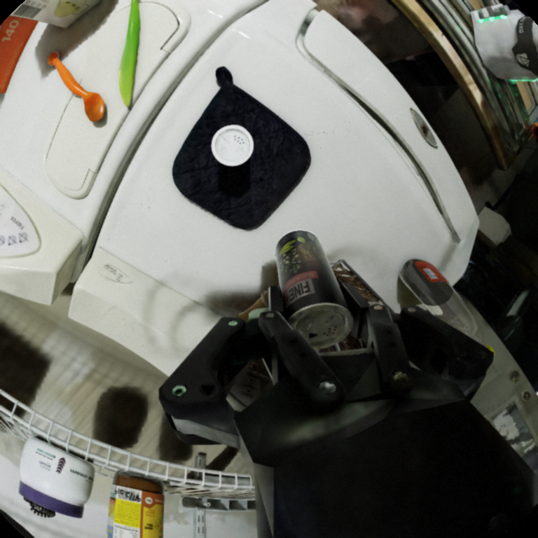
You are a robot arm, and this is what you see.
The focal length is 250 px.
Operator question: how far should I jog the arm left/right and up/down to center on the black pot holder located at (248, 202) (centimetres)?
5.0 cm to the left, 5.0 cm up
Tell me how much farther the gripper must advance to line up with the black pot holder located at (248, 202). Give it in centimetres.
19.7 cm
